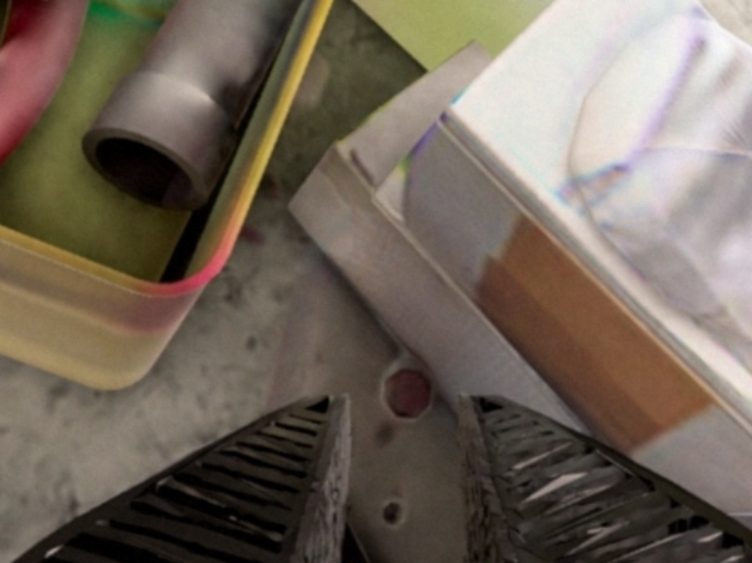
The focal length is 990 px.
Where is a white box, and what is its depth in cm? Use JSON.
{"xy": [655, 279], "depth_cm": 17.5}
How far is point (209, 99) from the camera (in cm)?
20.3
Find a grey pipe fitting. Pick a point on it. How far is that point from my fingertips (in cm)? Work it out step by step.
Where the fingertips would meet: pixel (404, 421), depth ≈ 13.2 cm
Grey pipe fitting: pixel (168, 154), depth ≈ 19.6 cm
Forward = object depth − fingertip depth = 19.6 − 13.2 = 6.4 cm
Right of the fingertips ≈ -4.7 cm
Down from the fingertips ≈ -3.5 cm
Total distance = √(forward² + right² + down²) = √(6.4² + (-4.7)² + (-3.5)²) = 8.7 cm
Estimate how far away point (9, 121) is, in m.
0.202
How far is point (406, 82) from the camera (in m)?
0.302
